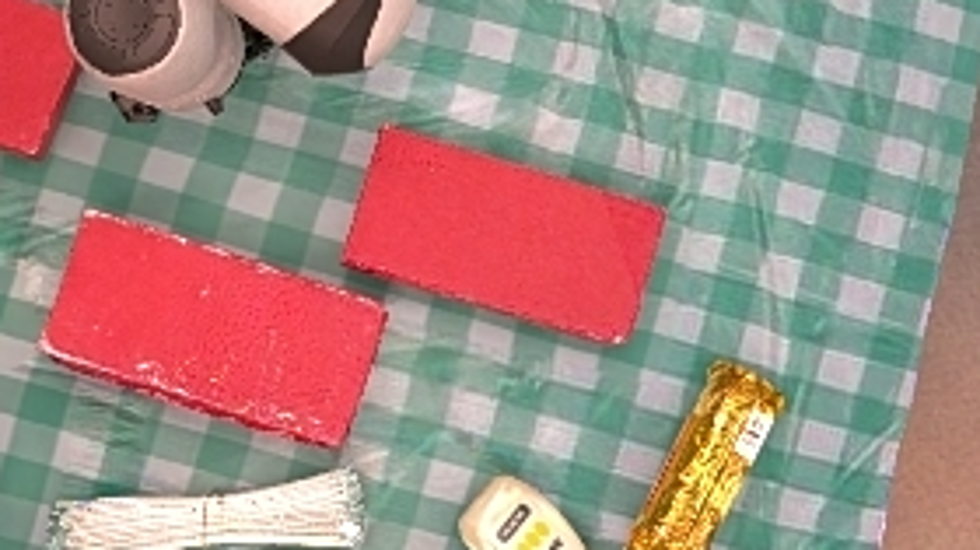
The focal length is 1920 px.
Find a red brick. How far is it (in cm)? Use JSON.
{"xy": [428, 211], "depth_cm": 149.7}
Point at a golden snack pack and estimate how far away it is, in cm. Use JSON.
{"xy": [719, 474], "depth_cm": 149.9}
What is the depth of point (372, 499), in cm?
151.9
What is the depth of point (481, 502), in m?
1.487
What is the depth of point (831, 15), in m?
1.592
